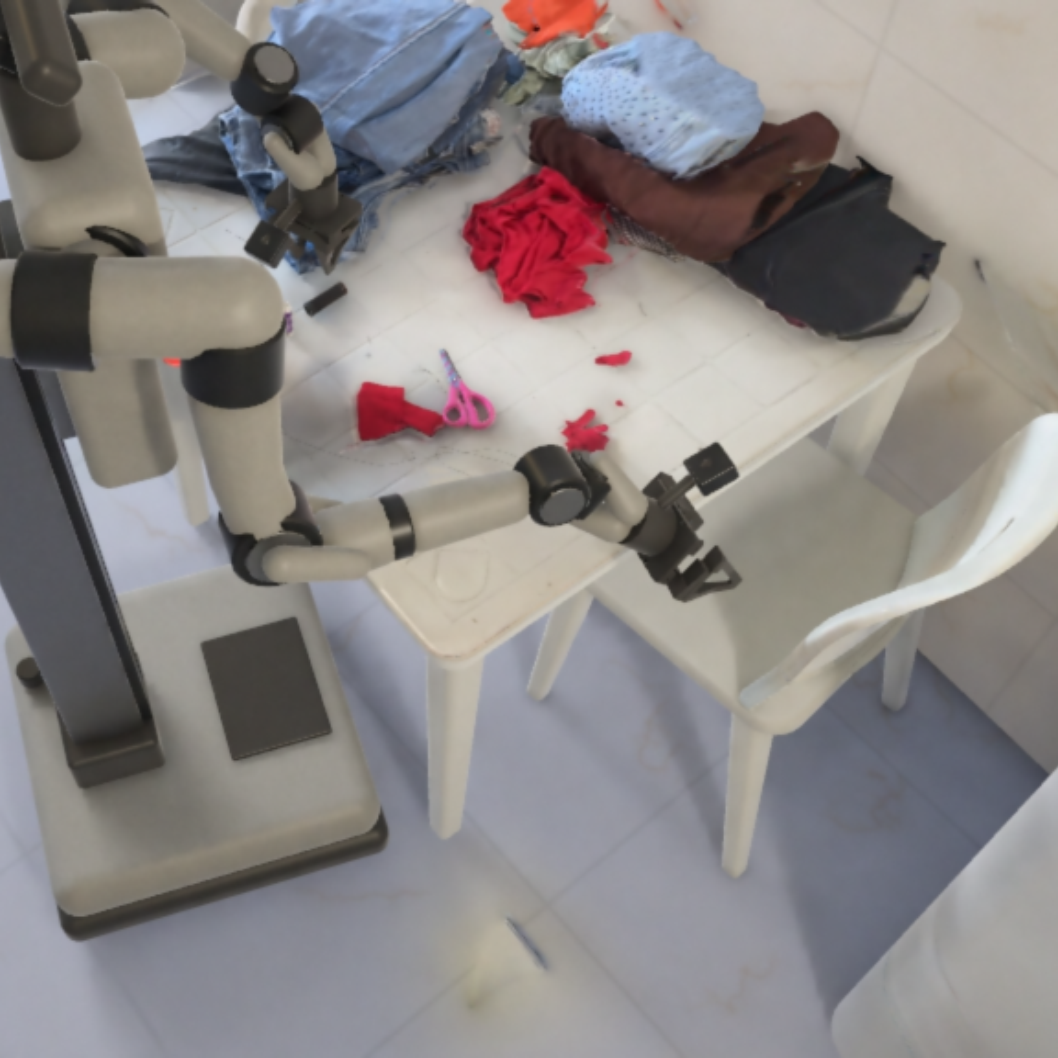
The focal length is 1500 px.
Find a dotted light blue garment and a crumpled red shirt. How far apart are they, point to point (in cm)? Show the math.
Dotted light blue garment: pixel (709, 118), depth ≈ 188.9 cm
Crumpled red shirt: pixel (539, 256), depth ≈ 190.4 cm
Gap in the image plane ≈ 27.2 cm
Depth gap = 190.4 - 188.9 = 1.5 cm
Straight-line distance = sqrt(gap in the image plane^2 + depth gap^2) = sqrt(27.2^2 + 1.5^2) = 27.2 cm
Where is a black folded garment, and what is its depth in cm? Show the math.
Location: (866, 276)
Edges: (789, 210), (890, 334)
Apparent span = sqrt((890 - 789)^2 + (334 - 210)^2) = 160 px
True span ≈ 20.4 cm
Depth = focal length * true span / apparent span = 1500 * 20.4 / 160 = 191.2 cm
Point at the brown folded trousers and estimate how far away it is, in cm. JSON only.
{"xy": [730, 195], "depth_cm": 187.2}
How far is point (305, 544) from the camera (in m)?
1.386
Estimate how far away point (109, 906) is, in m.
2.092
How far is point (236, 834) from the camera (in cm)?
209.4
